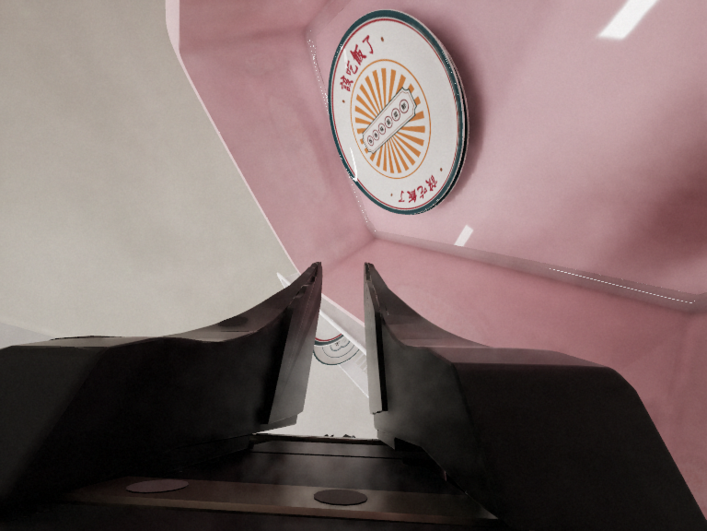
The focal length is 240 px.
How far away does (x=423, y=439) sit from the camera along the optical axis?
0.033 metres

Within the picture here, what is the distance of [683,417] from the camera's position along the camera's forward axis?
117 millimetres

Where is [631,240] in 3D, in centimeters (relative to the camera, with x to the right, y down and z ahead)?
(19.3, -1.8, 16.5)

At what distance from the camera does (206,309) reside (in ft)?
2.280

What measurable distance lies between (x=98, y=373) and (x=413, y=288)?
25.5 centimetres

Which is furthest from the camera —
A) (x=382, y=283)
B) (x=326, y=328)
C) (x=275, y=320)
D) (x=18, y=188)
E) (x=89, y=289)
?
(x=326, y=328)

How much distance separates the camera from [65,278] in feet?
1.323

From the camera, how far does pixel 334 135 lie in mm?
304

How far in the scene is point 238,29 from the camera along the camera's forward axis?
0.227 meters

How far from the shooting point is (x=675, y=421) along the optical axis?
0.118 meters

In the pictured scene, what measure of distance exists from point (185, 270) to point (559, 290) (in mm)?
667

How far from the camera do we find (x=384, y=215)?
1.188 ft

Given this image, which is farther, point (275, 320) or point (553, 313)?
point (553, 313)

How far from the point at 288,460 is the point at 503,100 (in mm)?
241

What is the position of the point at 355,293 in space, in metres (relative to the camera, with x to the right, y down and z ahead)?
(0.003, 0.035, 0.294)

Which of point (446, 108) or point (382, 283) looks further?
point (446, 108)

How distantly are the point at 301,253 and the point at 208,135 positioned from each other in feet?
0.863
